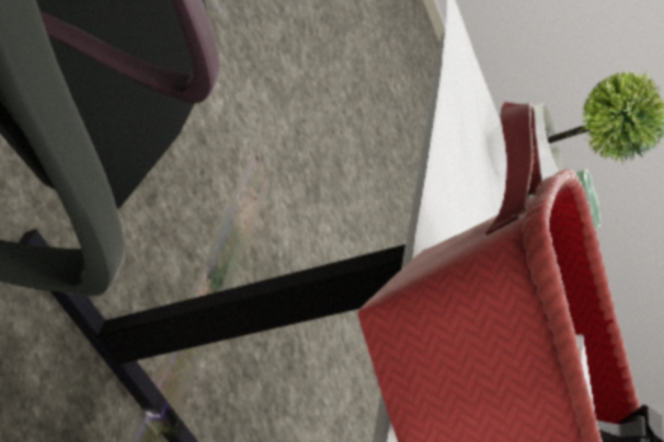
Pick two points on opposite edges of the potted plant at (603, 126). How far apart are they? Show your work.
Real span ≈ 10.0 cm
Opposite edges: (597, 83), (608, 156)
Span in the image = √((608 − 597)² + (156 − 83)²) = 74 px
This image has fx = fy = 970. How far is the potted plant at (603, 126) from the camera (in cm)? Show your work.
Distance = focal length × real span ÷ span in the image = 970 × 10.0 ÷ 74 = 131.1 cm
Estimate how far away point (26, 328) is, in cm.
147.2
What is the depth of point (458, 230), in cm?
110.4
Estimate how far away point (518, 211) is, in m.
0.748
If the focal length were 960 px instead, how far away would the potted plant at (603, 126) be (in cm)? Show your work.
Distance = focal length × real span ÷ span in the image = 960 × 10.0 ÷ 74 = 129.7 cm
